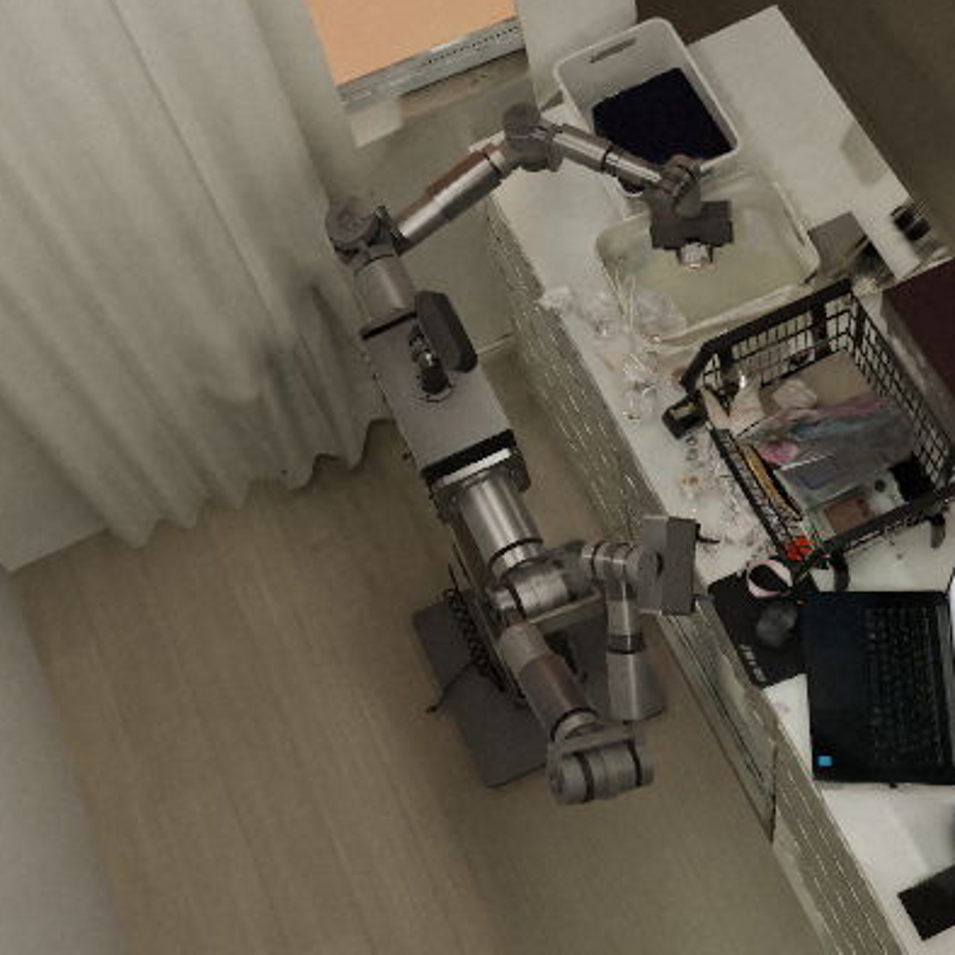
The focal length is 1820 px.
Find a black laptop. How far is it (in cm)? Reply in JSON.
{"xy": [922, 662], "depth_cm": 315.0}
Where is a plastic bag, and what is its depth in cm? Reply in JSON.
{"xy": [658, 321], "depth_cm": 346.3}
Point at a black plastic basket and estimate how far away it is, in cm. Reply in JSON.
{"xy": [798, 306], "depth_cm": 324.1}
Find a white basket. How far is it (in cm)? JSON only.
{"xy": [626, 73], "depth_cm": 379.7}
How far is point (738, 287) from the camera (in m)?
3.567
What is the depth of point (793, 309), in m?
3.241
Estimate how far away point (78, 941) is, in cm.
399.2
